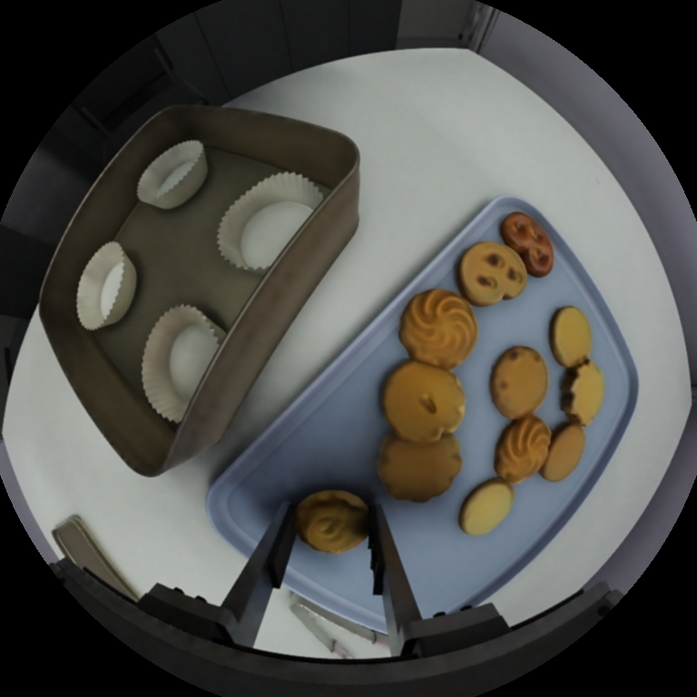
(1) Tell me if the white paper cup at column 109, row 280 is nearer to the camera than 25 cm. (Y/N)
Solution: Y
(2) Camera-to-light brown pretzel cookie at column 498, row 279 range (cm)? Just the number.
Solution: 12.3
(3) What's the 3D distance the point at column 314, row 107 to the white paper cup at column 109, row 280 (cm)? Just the number.
Solution: 22.2
(4) If I'm looking through this camera, how far away is the brown swirl cookie at column 521, row 442 (cm)? Just the number.
Solution: 11.6
(5) which of the point at column 597, row 255 and the yellow swirl cookie at column 340, row 520 does the camera see from farther away
Solution: point at column 597, row 255
